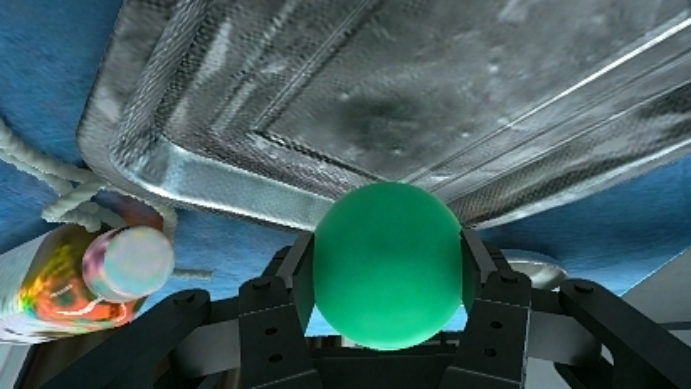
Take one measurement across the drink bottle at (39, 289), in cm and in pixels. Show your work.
Real size ≈ 6.6 cm
Edges: (19, 246), (62, 338)
Size in pixels = √((62 - 19)² + (338 - 246)²) = 102 px
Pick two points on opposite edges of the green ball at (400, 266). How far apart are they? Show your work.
Real size ≈ 5.2 cm
Edges: (313, 266), (461, 266)
Size in pixels = 461 - 313 = 148 px
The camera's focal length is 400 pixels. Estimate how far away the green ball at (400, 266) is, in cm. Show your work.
Distance from the camera = focal length × real size / size in pixels = 400 × 5.2 / 148 = 14.1 cm
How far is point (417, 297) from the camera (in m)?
0.130
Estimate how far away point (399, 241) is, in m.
0.131
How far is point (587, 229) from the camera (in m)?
0.283
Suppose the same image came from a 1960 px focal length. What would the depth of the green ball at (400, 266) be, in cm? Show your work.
Distance from the camera = focal length × real size / size in pixels = 1960 × 5.2 / 148 = 68.9 cm
